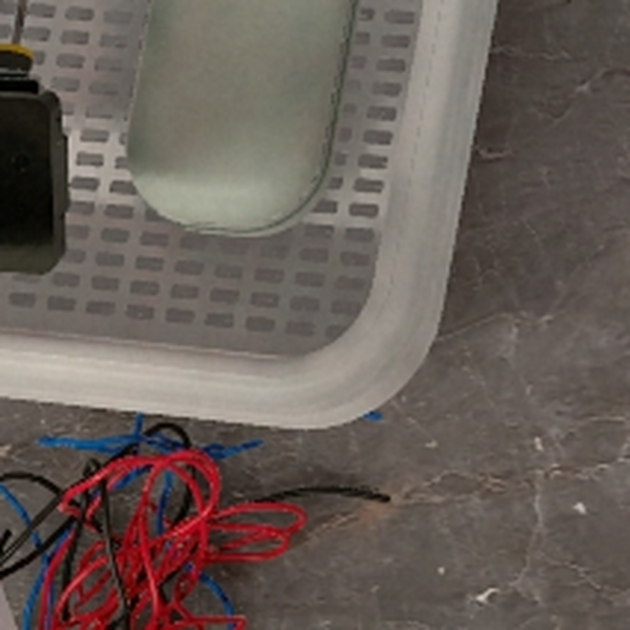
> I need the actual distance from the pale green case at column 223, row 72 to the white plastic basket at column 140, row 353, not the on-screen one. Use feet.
About 0.4 feet, straight-line.
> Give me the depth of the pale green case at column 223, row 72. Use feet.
6.3 feet or so.
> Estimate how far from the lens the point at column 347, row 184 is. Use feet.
Close to 6.3 feet.
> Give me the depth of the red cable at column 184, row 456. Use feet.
About 6.3 feet from the camera.
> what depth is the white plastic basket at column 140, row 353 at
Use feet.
Roughly 6.0 feet.
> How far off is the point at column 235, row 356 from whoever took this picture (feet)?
Roughly 6.0 feet from the viewpoint.
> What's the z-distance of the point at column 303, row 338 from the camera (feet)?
Approximately 6.3 feet.
